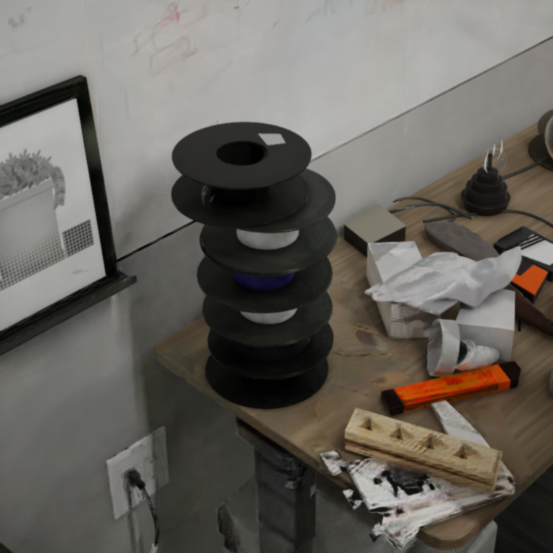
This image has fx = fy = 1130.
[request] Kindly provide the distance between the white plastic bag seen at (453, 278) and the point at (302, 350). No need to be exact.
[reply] My estimate is 0.3 m.
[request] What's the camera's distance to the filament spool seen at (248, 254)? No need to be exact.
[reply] I'd estimate 1.6 m.
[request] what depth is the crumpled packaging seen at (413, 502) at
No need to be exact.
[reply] Looks like 1.6 m.
